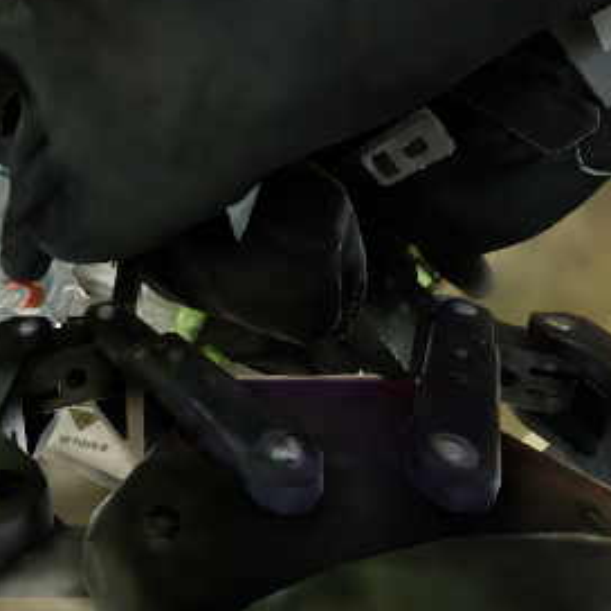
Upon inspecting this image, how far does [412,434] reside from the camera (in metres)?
0.09

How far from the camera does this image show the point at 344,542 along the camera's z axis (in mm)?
74

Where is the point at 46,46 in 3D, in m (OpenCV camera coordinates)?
(-0.066, -0.067, 0.090)

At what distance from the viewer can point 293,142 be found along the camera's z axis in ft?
0.27

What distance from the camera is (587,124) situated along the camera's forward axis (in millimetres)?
90

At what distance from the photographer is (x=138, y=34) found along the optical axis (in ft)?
0.26

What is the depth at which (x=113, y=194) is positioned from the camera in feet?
0.32

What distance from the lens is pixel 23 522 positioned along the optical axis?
0.205 ft

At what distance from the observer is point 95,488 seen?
0.833 feet

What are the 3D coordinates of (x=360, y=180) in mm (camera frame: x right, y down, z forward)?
(11, -38, 134)

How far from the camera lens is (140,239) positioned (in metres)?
0.11

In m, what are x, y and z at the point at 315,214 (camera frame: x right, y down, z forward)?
(-0.001, -0.024, 0.113)
